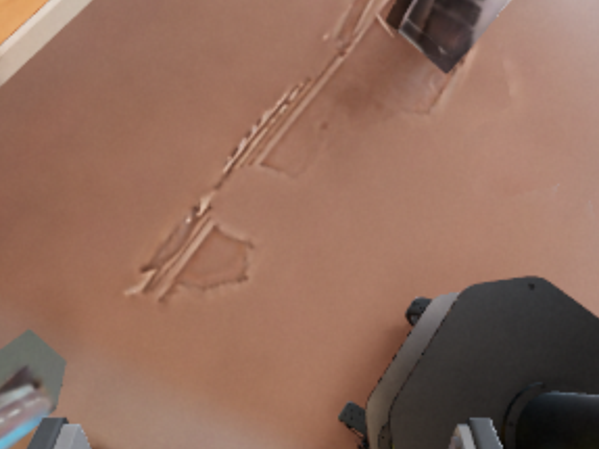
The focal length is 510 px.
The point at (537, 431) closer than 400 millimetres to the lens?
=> Nope.
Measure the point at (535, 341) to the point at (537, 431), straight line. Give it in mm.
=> Roughly 166 millimetres.
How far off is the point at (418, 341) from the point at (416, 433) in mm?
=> About 218 millimetres apart.
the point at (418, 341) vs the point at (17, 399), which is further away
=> The point at (418, 341) is further.
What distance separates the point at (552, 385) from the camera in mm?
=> It's about 862 millimetres away.
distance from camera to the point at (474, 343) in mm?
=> I'd say 874 millimetres.
